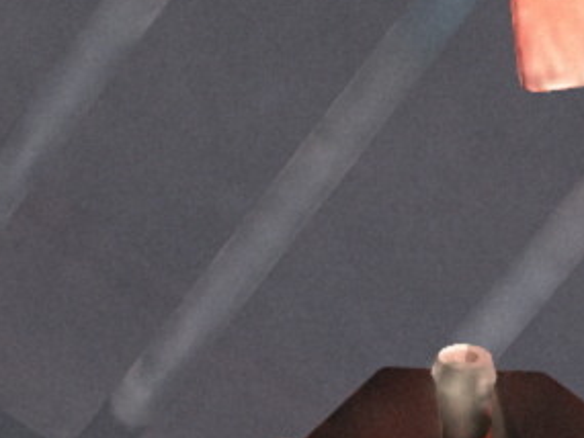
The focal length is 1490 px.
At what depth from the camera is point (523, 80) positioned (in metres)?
0.134

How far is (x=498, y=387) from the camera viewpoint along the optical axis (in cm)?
10.3

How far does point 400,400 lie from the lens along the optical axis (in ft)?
0.327

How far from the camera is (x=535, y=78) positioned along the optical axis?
0.133 metres
